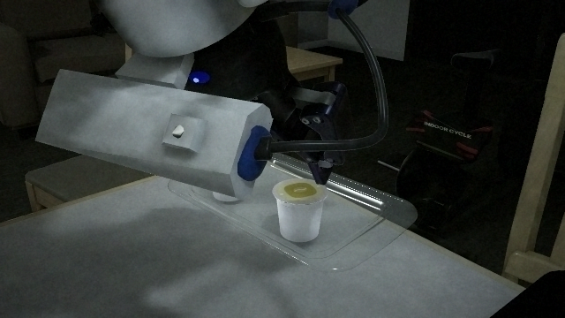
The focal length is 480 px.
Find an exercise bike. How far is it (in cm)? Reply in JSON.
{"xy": [426, 186], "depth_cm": 173.9}
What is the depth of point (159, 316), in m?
0.351
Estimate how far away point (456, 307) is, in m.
0.361
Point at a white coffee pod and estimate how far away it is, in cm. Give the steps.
Position in the image: (297, 206)
Edge pixels: (300, 178), (300, 241)
Apparent size = 241 - 178 = 63 px
Physical size ≈ 5.9 cm
Distance = focal length * physical size / apparent size = 480 * 5.9 / 63 = 45.0 cm
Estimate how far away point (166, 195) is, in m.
0.522
